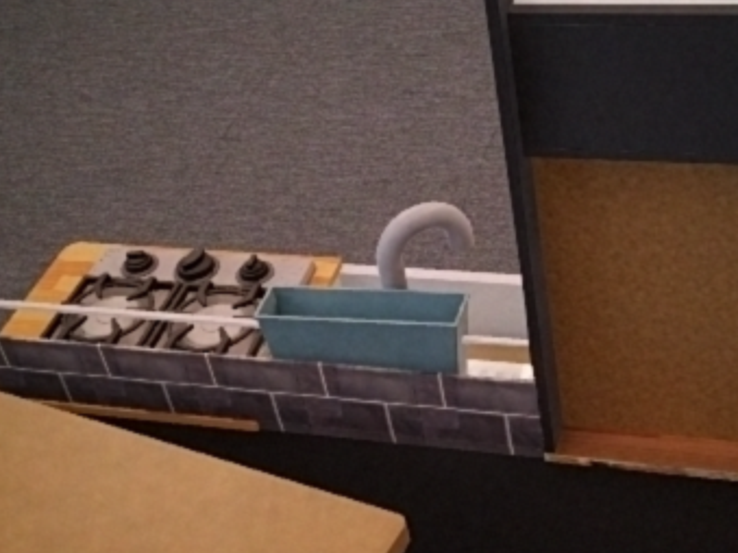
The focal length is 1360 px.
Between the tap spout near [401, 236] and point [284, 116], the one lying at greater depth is point [284, 116].
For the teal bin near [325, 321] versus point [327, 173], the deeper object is point [327, 173].
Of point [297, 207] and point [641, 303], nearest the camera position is point [641, 303].
